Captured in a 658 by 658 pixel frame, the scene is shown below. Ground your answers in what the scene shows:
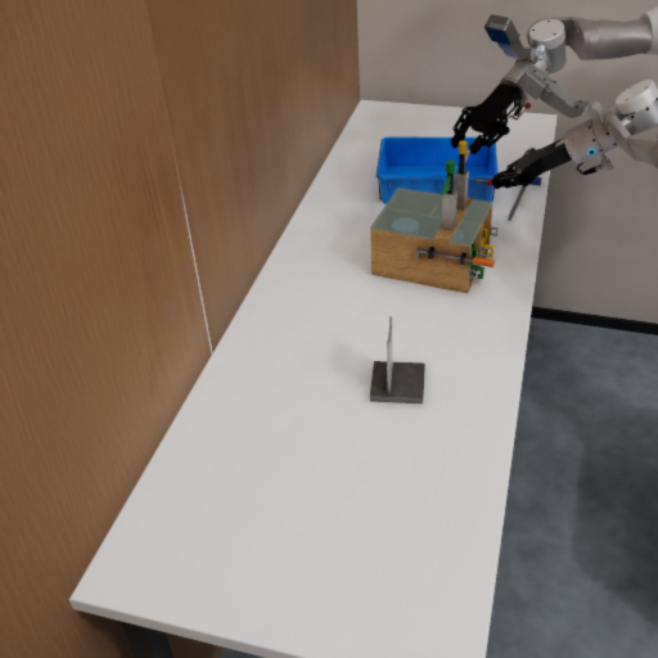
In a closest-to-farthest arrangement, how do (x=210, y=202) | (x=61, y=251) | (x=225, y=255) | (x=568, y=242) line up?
(x=61, y=251) → (x=210, y=202) → (x=225, y=255) → (x=568, y=242)

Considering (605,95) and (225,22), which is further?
(605,95)

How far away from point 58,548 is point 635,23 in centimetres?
125.4

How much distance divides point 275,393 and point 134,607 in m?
0.394

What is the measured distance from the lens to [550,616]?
64.21 inches

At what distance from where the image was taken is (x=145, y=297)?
111.1cm

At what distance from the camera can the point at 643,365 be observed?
2176 millimetres

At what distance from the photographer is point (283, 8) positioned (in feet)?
4.859

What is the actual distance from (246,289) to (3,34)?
757 millimetres

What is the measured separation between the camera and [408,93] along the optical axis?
81.14 inches

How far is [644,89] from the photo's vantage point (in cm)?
121.6

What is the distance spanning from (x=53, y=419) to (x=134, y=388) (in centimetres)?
18.8

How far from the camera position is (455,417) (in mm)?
1218

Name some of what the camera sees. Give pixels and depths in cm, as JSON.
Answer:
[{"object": "stand", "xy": [402, 379], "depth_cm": 126.9}]

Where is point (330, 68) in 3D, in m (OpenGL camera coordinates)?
(0.004, 0.570, -1.820)

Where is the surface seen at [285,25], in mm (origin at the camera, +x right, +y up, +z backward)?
(-78, 550, -1505)

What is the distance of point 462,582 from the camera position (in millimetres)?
1001

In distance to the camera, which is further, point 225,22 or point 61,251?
point 225,22
